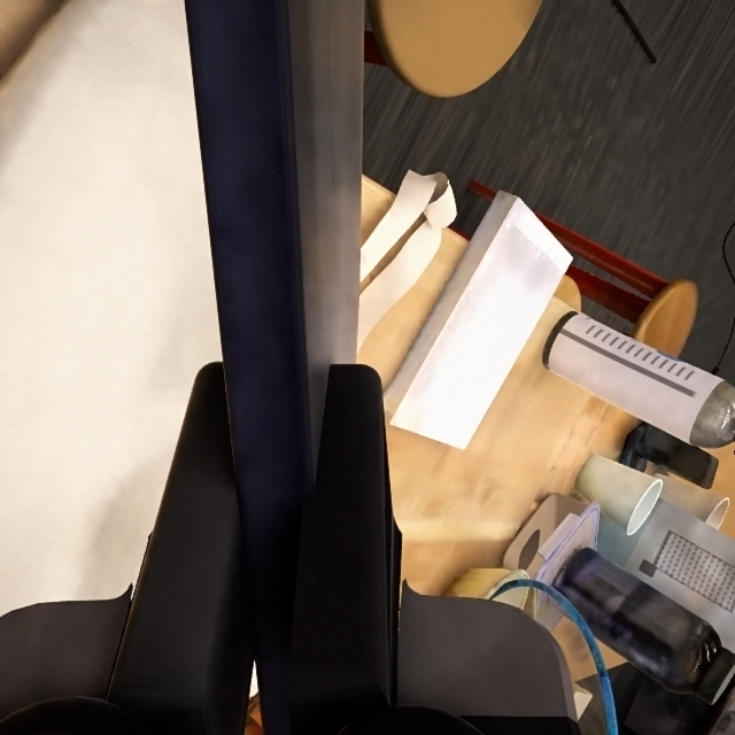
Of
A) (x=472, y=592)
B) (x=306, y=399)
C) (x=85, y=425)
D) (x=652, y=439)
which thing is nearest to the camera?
(x=306, y=399)

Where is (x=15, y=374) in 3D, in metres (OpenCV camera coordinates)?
(-0.159, 0.003, 0.387)

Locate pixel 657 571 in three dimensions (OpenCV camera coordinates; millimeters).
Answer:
(415, 292, 1224)

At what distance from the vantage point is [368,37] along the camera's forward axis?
1.229 meters

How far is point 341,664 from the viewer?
5.6 centimetres

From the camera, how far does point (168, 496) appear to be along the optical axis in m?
0.068

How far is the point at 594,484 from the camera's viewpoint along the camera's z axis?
1144mm

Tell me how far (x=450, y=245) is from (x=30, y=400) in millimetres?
382

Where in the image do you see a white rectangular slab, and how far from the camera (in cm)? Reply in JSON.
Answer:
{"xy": [498, 271], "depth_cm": 72.2}

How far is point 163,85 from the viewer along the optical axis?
0.382 m

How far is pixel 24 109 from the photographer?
35.0 cm

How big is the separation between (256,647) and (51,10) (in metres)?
0.369

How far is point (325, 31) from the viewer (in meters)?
0.070

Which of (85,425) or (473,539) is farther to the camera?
(473,539)

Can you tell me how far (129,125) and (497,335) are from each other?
455 mm

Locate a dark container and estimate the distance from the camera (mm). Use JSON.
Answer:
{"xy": [667, 659], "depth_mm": 986}

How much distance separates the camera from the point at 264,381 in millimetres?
61

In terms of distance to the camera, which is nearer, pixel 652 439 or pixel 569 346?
pixel 569 346

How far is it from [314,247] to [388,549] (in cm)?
2.4

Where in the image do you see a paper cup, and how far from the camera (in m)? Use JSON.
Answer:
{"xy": [627, 492], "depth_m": 1.113}
